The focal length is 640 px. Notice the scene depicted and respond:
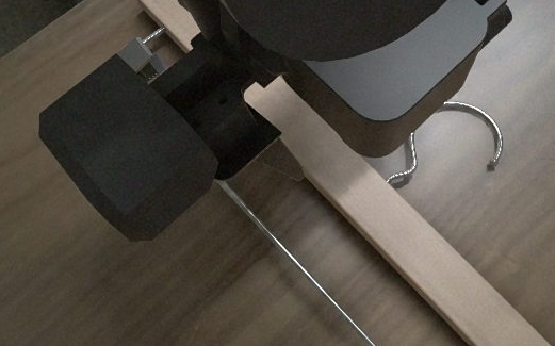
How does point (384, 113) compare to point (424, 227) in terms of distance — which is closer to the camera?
point (384, 113)

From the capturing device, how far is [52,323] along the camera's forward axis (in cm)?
33.9

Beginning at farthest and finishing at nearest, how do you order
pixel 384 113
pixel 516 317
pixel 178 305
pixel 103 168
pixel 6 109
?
pixel 6 109 → pixel 178 305 → pixel 516 317 → pixel 103 168 → pixel 384 113

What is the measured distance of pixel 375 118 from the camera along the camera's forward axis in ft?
0.55

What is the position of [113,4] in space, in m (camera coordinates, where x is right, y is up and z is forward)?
(-0.098, 0.101, 0.388)

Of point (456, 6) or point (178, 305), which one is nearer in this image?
point (456, 6)

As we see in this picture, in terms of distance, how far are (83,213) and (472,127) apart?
0.22 metres

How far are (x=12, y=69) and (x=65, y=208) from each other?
0.09 metres

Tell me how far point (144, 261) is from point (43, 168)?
78 mm

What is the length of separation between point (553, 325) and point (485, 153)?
0.315 feet

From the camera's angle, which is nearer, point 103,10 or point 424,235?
point 424,235

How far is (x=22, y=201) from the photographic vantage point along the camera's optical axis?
35.7 cm

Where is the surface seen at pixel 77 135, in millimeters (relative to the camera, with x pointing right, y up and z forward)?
(-65, 12, 215)

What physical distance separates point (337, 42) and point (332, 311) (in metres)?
0.24

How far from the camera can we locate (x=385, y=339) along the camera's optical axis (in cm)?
32.7

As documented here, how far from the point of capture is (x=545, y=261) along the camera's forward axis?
33.3cm

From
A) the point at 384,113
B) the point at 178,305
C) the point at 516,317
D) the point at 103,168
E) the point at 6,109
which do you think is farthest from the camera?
the point at 6,109

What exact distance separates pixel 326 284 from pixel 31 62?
8.34 inches

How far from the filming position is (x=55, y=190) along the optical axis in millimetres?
358

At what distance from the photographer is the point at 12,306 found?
0.34 m

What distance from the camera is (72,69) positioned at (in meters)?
0.38

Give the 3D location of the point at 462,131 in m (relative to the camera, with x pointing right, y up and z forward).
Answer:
(0.104, 0.023, 0.355)

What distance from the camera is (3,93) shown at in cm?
37.5
